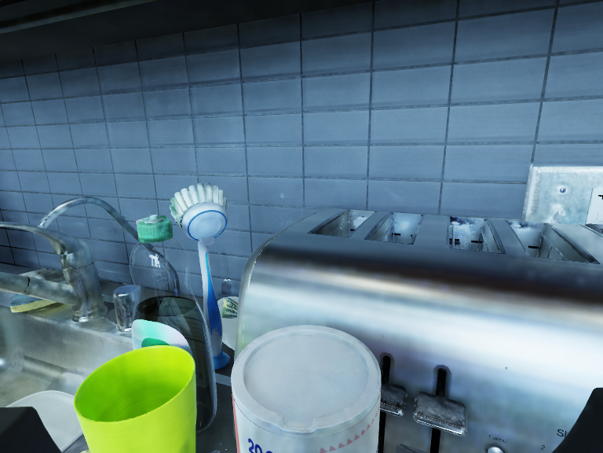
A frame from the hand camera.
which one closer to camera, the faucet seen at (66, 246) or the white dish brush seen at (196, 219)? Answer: The white dish brush is closer to the camera.
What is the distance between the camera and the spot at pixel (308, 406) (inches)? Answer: Depth: 5.7 in.
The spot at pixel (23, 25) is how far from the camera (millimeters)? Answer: It's about 443 mm away.
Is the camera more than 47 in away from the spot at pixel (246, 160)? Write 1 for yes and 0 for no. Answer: 0
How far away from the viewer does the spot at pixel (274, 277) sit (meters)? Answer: Its depth is about 0.256 m.
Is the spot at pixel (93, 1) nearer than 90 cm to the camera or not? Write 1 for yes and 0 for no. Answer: 1
